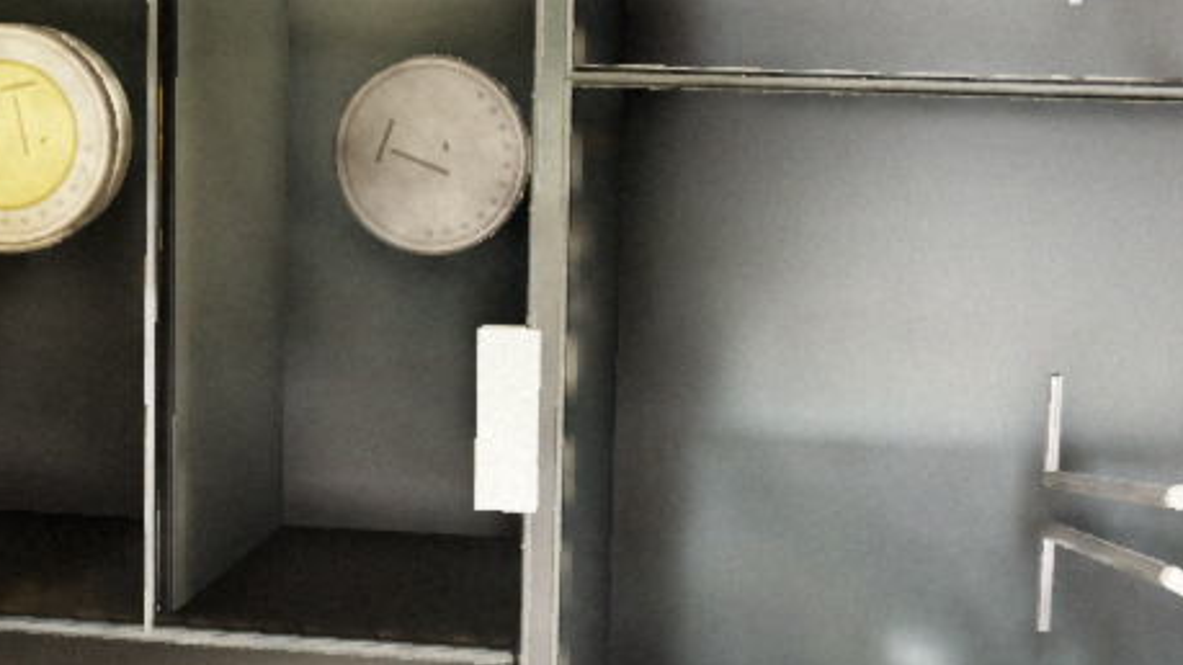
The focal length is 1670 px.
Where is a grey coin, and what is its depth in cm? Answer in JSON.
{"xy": [447, 130], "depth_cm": 19.9}
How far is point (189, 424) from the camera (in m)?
0.177
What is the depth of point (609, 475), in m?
0.198
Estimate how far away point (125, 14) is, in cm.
20.6
